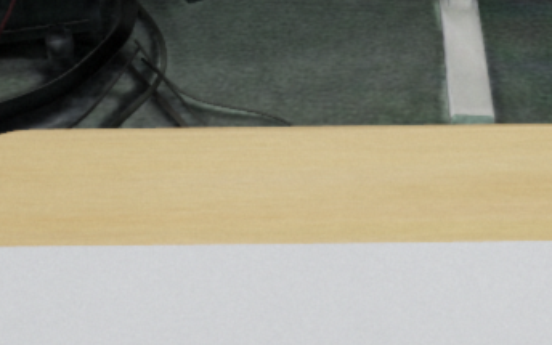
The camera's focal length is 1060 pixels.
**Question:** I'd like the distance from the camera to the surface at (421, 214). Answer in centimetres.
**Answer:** It's roughly 40.1 cm from the lens.

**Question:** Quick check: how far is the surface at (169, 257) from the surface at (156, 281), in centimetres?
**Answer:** Roughly 1.2 cm.

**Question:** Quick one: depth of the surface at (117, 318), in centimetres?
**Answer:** 33.3 cm from the camera.

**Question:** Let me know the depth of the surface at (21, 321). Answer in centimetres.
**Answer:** Looks like 33.3 cm.

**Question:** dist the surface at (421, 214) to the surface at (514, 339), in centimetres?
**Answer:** Approximately 9.0 cm.

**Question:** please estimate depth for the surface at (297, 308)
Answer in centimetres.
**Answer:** Close to 33.4 cm.

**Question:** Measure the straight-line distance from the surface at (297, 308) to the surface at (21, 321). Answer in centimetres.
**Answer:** Roughly 8.6 cm.

